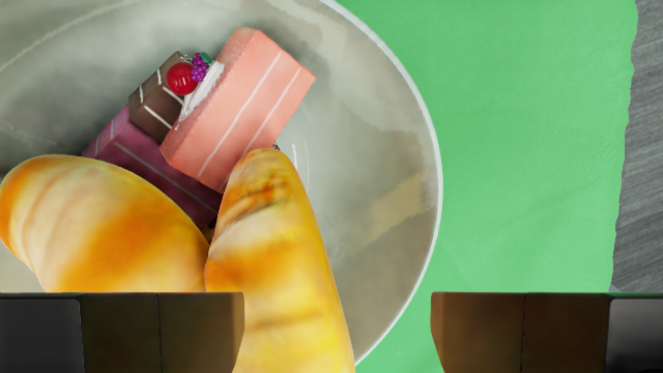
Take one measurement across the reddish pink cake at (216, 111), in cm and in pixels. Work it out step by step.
Actual size ~ 6.4 cm
Edges: (172, 165), (274, 42)
Size in pixels = sqrt((274 - 172)**2 + (165 - 42)**2) = 160 px
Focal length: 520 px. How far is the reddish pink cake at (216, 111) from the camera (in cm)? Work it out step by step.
Distance from the camera = focal length * actual size / size in pixels = 520 * 6.4 / 160 = 20.8 cm
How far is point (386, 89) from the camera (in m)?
0.202
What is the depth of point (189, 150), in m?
0.202
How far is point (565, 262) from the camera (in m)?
0.405
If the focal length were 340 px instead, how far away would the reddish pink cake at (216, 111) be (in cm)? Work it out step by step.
Distance from the camera = focal length * actual size / size in pixels = 340 * 6.4 / 160 = 13.6 cm
